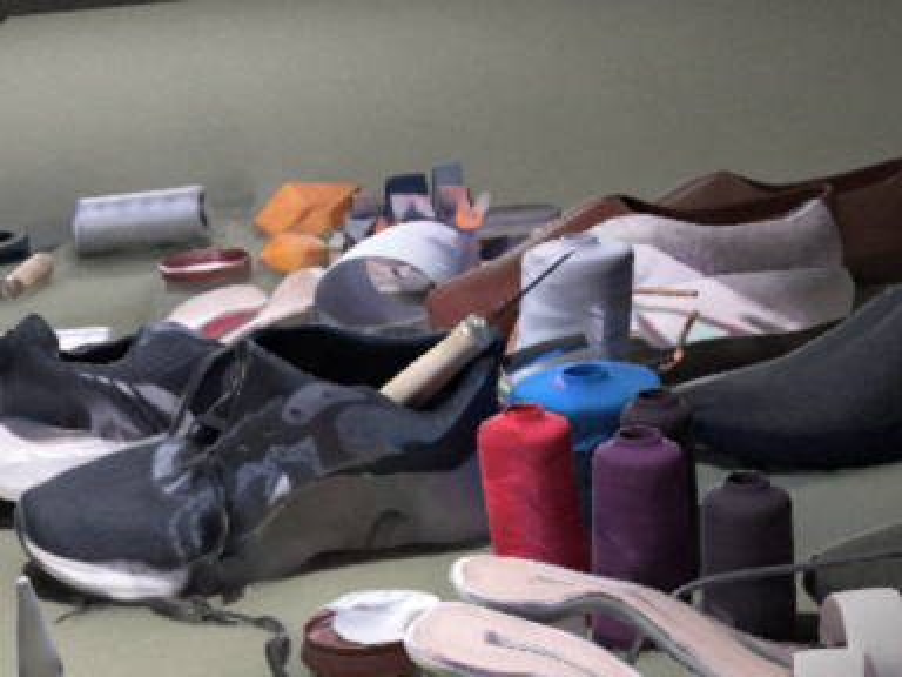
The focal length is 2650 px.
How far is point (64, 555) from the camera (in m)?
1.263
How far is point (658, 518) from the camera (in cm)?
115.5
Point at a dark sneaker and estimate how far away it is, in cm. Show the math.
Position in the image: (273, 504)
Opposite edges: (14, 523), (499, 401)
Size in pixels = sqrt((499 - 14)**2 + (523 - 401)**2) = 500 px
Real size ~ 24.0 cm
Distance = focal length * real size / size in pixels = 2650 * 24.0 / 500 = 127.2 cm
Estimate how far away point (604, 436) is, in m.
1.240
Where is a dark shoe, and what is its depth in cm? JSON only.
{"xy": [874, 384], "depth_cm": 135.2}
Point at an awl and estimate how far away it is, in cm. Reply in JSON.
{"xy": [421, 372], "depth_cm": 128.3}
